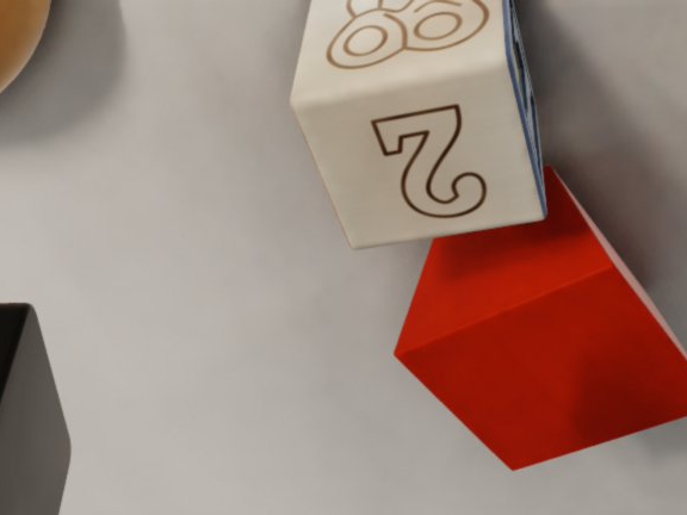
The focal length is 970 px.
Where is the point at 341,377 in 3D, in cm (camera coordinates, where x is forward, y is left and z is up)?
(22.2, 0.0, -2.7)

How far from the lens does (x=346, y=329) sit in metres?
0.211

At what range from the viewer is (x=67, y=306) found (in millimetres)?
214

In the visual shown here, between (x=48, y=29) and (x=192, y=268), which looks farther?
(x=192, y=268)

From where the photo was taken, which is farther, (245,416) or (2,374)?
(245,416)

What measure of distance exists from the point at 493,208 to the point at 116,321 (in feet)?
0.346

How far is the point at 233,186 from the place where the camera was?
18.6 cm

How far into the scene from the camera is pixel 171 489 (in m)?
0.263

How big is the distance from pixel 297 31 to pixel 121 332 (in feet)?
0.296

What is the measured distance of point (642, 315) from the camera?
0.154 metres

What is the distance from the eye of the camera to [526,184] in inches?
5.49

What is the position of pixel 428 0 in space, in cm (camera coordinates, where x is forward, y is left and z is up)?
(14.2, -1.2, 3.7)

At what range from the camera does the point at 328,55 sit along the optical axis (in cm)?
13.9

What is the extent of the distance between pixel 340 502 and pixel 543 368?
0.363 feet

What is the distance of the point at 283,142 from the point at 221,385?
0.075m

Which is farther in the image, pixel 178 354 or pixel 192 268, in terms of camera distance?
pixel 178 354

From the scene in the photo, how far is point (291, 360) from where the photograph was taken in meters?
0.220
